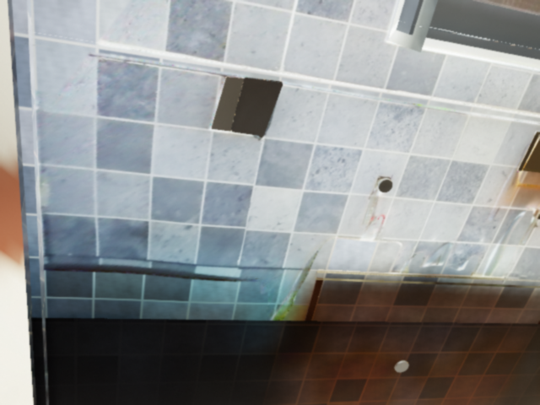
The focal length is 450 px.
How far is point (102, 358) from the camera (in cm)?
113.2
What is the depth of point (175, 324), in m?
1.125
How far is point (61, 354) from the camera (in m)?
1.102
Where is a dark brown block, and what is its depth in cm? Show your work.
Position in the image: (258, 101)
Edge pixels: (249, 134), (263, 79)
Size in the image = sqrt((263 - 249)**2 + (134 - 79)**2) = 57 px
Real size ~ 11.3 cm
Distance = focal length * real size / size in the image = 450 * 11.3 / 57 = 89.2 cm
